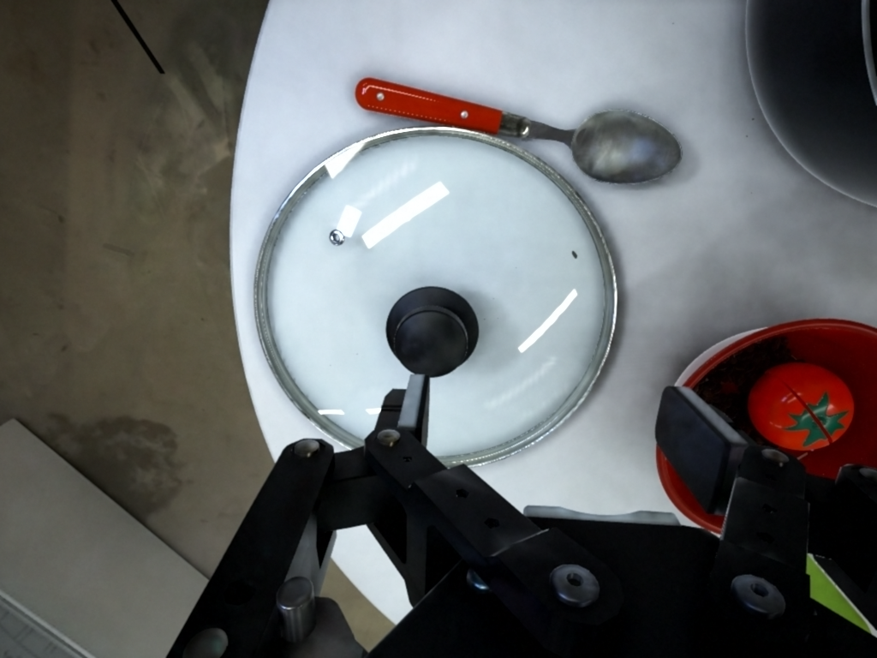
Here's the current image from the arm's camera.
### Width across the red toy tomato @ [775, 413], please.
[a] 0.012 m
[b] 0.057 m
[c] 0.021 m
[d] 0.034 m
d

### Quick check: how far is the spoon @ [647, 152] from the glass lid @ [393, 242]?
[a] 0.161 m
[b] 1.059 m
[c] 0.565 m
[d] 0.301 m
a

